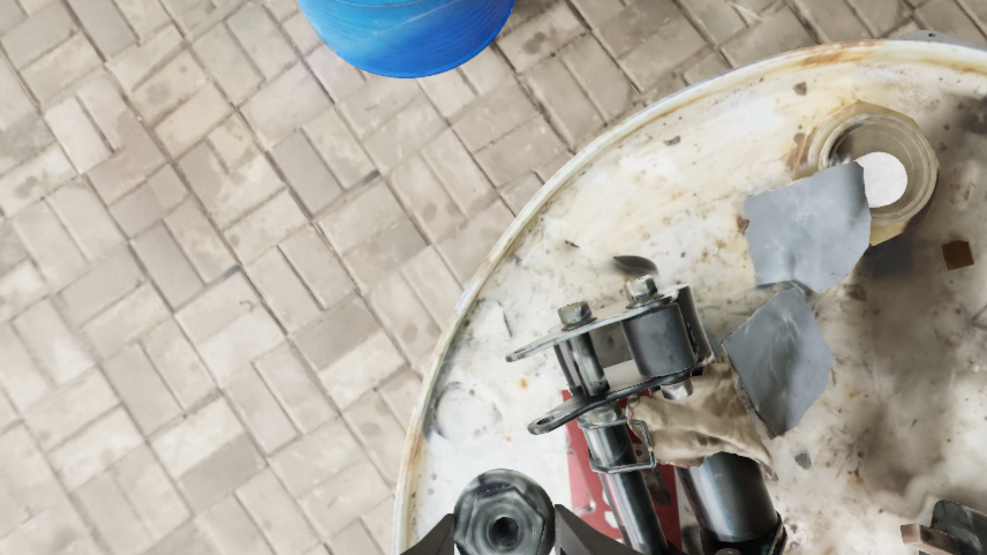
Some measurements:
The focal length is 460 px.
sideways and vertical correction to aim the gripper at the grey sheet near x=803, y=248? Answer in cm.
=> right by 18.5 cm, then up by 8.9 cm
Distance and direction, both horizontal and vertical, from the gripper's aim to the black shock absorber assembly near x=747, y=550? Answer in cm.
=> right by 12.3 cm, then down by 5.6 cm
Estimate the distance between the fingertips and the dirty tan cloth near x=683, y=441. Answer in cm.
=> 11.7 cm
would 30 cm of forward travel leave the gripper short of the grey sheet near x=803, y=248
Reply YES or NO.
=> NO
How far must the end effector move forward until its tips are level with the black shock absorber assembly? Answer in cm.
=> 5.9 cm
